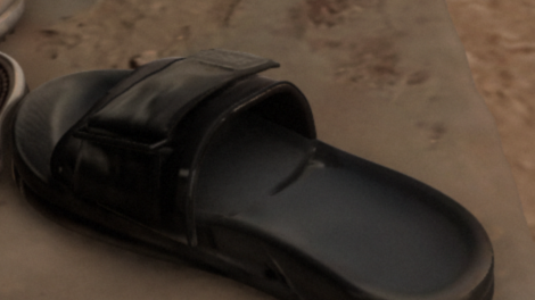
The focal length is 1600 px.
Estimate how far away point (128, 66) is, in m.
0.977
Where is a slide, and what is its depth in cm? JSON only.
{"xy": [227, 188], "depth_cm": 84.7}
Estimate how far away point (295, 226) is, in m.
0.815
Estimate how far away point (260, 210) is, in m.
0.827
